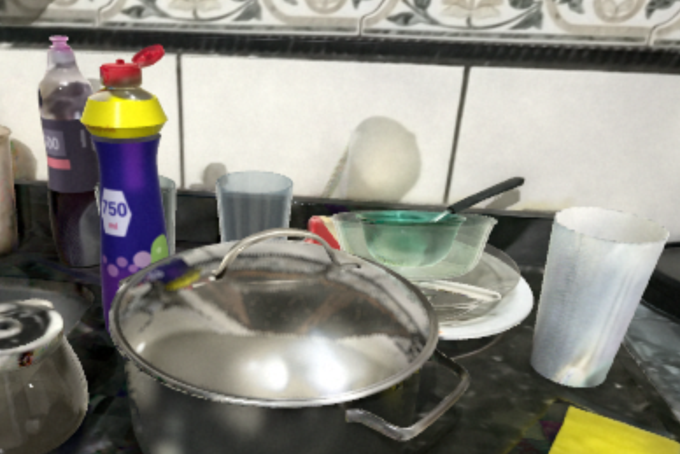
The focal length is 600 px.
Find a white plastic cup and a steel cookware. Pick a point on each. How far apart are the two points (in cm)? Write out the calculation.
White plastic cup: pixel (587, 316), depth ~ 51.3 cm
Steel cookware: pixel (183, 312), depth ~ 38.2 cm
Difference across the image ~ 33.0 cm
Depth difference = 51.3 - 38.2 = 13.1 cm
Total distance = sqrt(difference across the image**2 + depth difference**2) = sqrt(33.0**2 + 13.1**2) = 35.5 cm
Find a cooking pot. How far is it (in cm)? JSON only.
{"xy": [365, 449], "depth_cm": 38.1}
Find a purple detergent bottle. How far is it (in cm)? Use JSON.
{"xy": [121, 141], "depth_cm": 52.3}
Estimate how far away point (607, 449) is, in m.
0.45
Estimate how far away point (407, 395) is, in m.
0.39
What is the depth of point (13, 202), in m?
0.78
